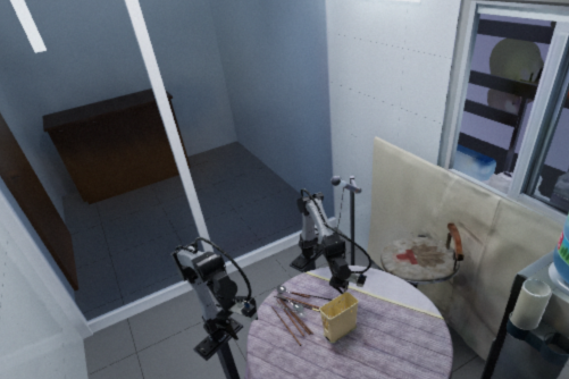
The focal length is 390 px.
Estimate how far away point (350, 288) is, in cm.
177.2
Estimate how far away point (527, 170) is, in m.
1.647
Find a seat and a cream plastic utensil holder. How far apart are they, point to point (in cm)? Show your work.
Seat: at (411, 267), depth ≈ 200.0 cm
Cream plastic utensil holder: at (339, 316), depth ≈ 147.0 cm
Gap in the image plane ≈ 46.8 cm
Depth gap = 200.0 - 147.0 = 53.0 cm
Distance = sqrt(gap in the image plane^2 + depth gap^2) = sqrt(46.8^2 + 53.0^2) = 70.7 cm
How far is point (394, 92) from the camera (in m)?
2.145
